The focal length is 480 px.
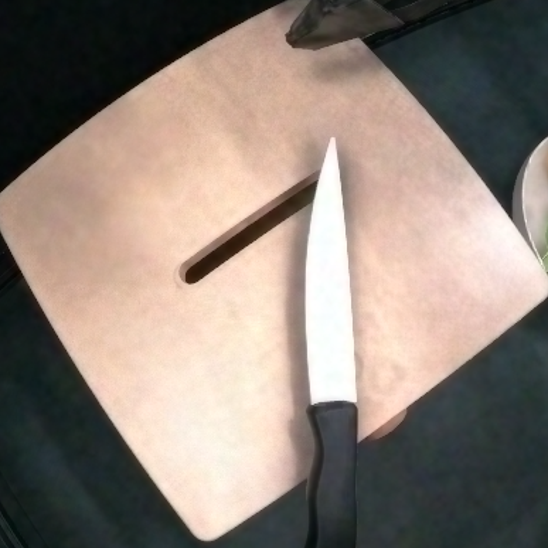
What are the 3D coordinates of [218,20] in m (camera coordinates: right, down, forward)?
(-0.029, -0.131, 0.225)

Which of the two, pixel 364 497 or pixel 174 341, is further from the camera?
pixel 364 497

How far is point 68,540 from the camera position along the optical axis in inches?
9.43

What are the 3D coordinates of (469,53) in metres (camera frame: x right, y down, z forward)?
(0.127, -0.154, 0.287)

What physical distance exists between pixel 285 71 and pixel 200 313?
9.1 centimetres

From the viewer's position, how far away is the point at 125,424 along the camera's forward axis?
14.6 cm

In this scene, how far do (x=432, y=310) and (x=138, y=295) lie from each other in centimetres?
9.5

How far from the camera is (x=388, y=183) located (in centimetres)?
15.6

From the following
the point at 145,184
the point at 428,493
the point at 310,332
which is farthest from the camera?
the point at 428,493

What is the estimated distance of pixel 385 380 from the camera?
144mm

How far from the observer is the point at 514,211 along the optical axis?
24.2cm

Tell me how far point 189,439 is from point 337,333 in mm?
57

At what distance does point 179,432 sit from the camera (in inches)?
5.68

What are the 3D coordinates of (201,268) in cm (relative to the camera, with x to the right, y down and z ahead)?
(-3.7, -0.3, 25.0)

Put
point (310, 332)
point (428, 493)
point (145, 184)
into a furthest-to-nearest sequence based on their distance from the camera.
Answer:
point (428, 493), point (145, 184), point (310, 332)

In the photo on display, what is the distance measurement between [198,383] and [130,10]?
0.160 meters

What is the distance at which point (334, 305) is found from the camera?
14.1cm

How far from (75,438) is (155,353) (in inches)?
5.73

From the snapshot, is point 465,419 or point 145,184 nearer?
point 145,184

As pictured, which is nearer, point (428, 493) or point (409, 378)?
point (409, 378)

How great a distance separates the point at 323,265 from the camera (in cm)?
14.2

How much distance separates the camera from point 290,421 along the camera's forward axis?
5.64 inches

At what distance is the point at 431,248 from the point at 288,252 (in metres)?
0.046
